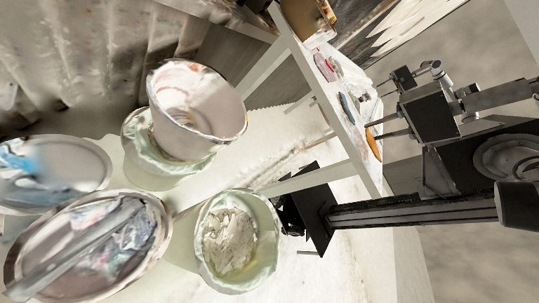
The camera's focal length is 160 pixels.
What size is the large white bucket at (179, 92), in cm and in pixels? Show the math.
Real size ~ 29.3 cm
Edges: (189, 59), (205, 156)
Apparent size = sqrt((205 - 189)**2 + (156 - 59)**2) = 98 px
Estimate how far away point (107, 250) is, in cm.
41.2
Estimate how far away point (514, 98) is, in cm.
31.1
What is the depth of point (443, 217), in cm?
72.0
